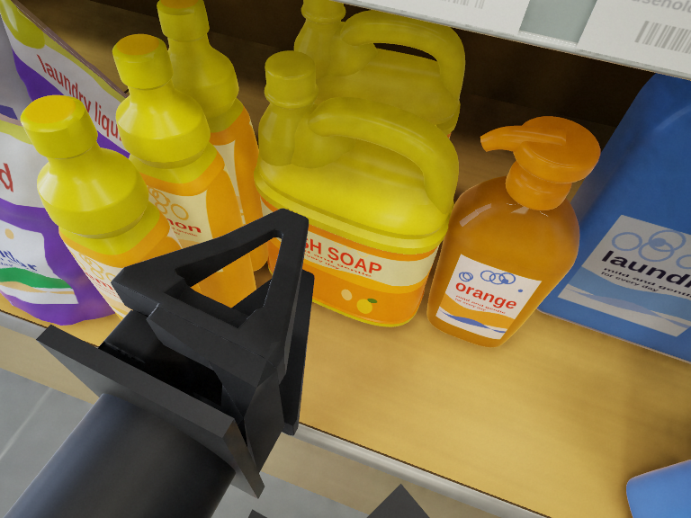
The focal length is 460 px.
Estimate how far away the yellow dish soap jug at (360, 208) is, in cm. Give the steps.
Real size ≈ 14.2 cm
Opposite edges: (254, 180), (446, 232)
Size in pixels = √((446 - 254)² + (232 - 180)²) = 199 px
Distance from the camera = focal length × real size / size in pixels = 460 × 14.2 / 199 = 32.8 cm
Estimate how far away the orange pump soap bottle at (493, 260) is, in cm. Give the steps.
Real size ≈ 8.2 cm
Opposite edges: (442, 241), (556, 285)
Size in pixels = √((556 - 442)² + (285 - 241)²) = 122 px
Distance from the camera = focal length × real size / size in pixels = 460 × 8.2 / 122 = 30.9 cm
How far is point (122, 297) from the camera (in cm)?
16.8
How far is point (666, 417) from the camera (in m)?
0.379
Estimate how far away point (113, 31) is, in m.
0.677
